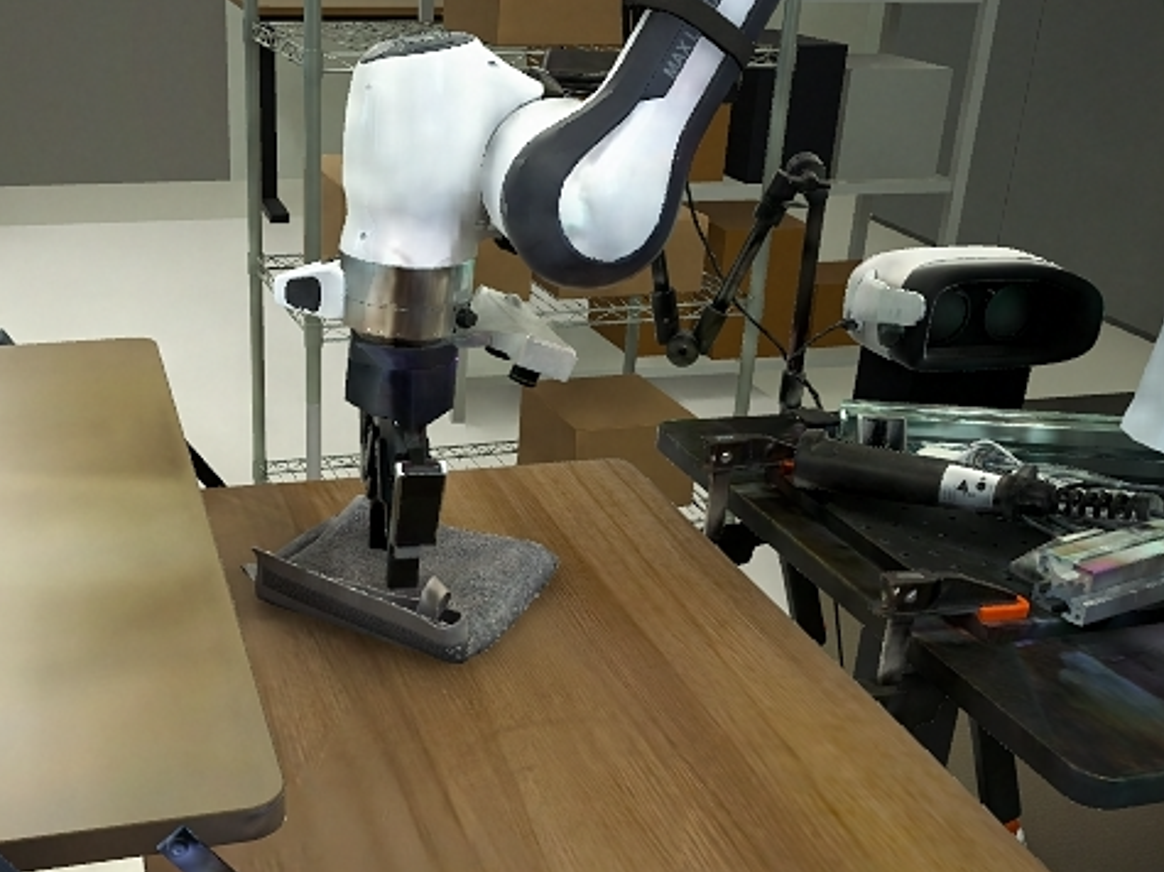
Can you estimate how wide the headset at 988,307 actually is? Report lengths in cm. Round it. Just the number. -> 11
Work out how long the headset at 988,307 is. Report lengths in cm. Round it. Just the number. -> 21
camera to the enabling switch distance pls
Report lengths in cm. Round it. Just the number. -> 108
